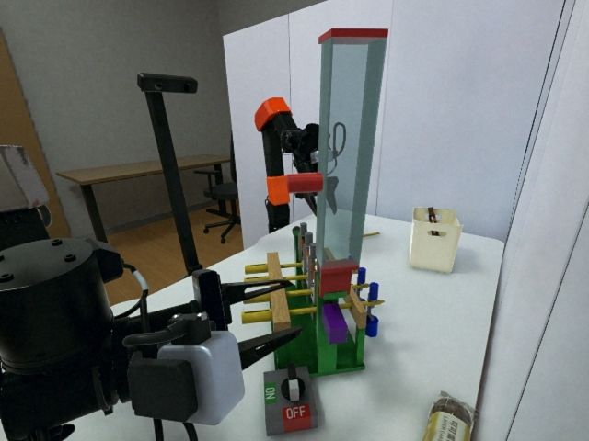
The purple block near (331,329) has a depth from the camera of 294 mm.
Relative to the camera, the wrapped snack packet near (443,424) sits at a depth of 285 mm.
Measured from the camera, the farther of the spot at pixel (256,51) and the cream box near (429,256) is the spot at pixel (256,51).
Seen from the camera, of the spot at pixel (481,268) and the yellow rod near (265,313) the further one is the spot at pixel (481,268).
